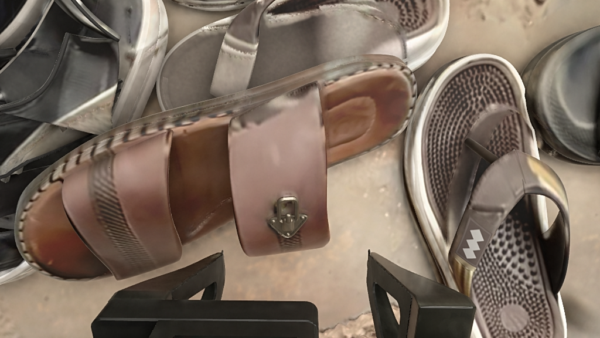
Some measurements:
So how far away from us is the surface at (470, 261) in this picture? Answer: around 26 cm
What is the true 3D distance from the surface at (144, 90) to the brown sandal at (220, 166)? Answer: around 9 cm
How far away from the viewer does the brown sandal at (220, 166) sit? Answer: around 26 cm
